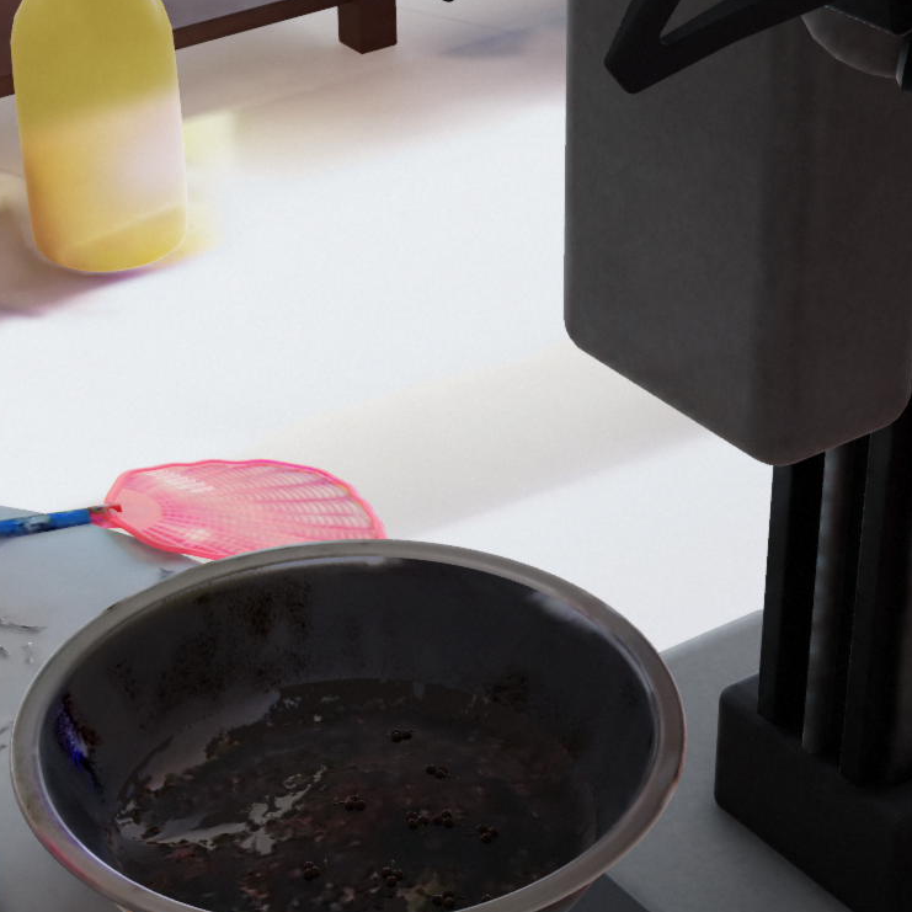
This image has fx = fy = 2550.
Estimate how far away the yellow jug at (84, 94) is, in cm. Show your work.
Physical size ≈ 15.8 cm
Opposite edges: (16, 101), (178, 85)
Size in pixels = √((178 − 16)² + (101 − 85)²) = 163 px
Depth = focal length × physical size / size in pixels = 2550 × 15.8 / 163 = 247.2 cm
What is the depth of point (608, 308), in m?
1.203
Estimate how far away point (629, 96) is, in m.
1.131
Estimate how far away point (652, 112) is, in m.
1.121
